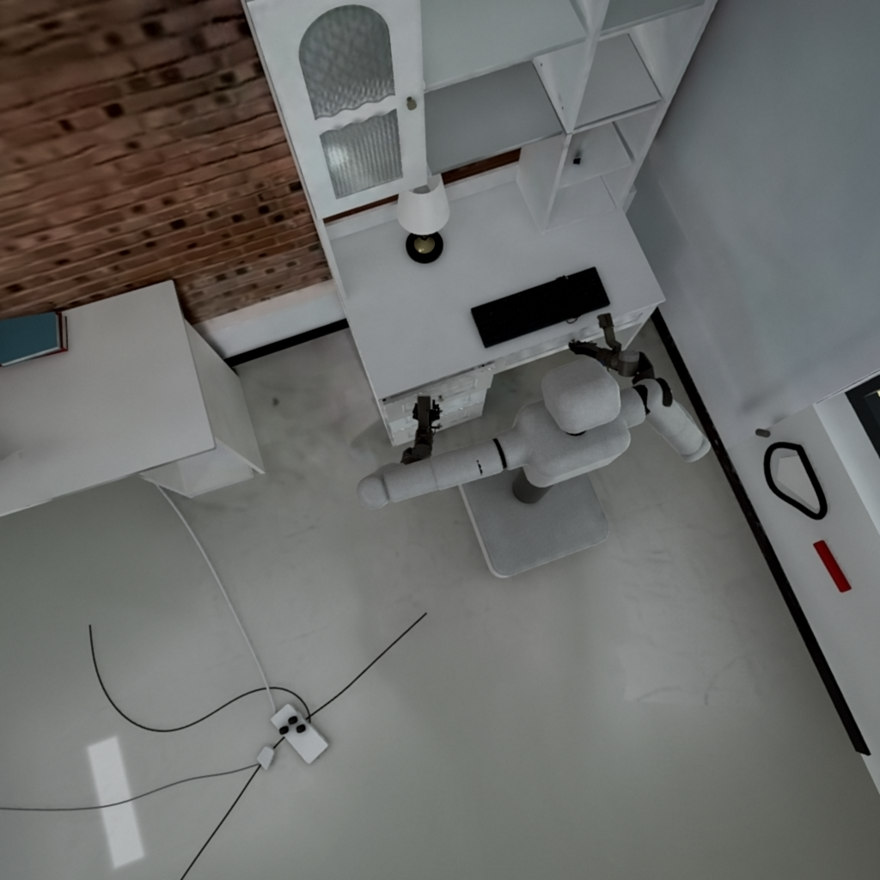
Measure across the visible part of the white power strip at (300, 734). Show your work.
Physical span ≈ 22.5 cm
Edges: (279, 711), (319, 754)
Apparent span = √((319 - 279)² + (754 - 711)²) = 59 px
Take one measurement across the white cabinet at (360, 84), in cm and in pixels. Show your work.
Physical span ≈ 30.0 cm
Edges: (281, 110), (422, 64)
Apparent span = √((422 - 281)² + (110 - 64)²) = 148 px
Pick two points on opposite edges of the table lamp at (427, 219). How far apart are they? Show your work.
Physical span ≈ 14.8 cm
Edges: (402, 226), (449, 214)
Apparent span = √((449 - 402)² + (226 - 214)²) = 49 px
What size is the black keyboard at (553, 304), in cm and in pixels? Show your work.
Physical span ≈ 44.6 cm
Edges: (477, 331), (604, 286)
Apparent span = √((604 - 477)² + (331 - 286)²) = 135 px
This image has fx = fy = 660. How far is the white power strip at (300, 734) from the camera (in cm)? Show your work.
Distance = focal length · physical span / apparent span = 660 · 22.5 / 59 = 251.7 cm
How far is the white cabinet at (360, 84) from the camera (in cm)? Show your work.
Distance = focal length · physical span / apparent span = 660 · 30.0 / 148 = 133.8 cm
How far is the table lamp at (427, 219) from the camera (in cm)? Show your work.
Distance = focal length · physical span / apparent span = 660 · 14.8 / 49 = 199.3 cm
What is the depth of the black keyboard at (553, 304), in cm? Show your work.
Distance = focal length · physical span / apparent span = 660 · 44.6 / 135 = 218.0 cm
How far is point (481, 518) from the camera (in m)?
2.541
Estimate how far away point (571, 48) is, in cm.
158.2
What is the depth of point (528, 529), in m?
2.530
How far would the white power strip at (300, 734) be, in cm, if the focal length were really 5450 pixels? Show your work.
Distance = focal length · physical span / apparent span = 5450 · 22.5 / 59 = 2078.4 cm
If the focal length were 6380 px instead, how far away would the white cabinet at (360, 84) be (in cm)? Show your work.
Distance = focal length · physical span / apparent span = 6380 · 30.0 / 148 = 1293.2 cm
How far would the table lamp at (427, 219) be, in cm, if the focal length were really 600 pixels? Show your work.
Distance = focal length · physical span / apparent span = 600 · 14.8 / 49 = 181.2 cm
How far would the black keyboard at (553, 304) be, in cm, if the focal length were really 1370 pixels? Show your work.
Distance = focal length · physical span / apparent span = 1370 · 44.6 / 135 = 452.6 cm
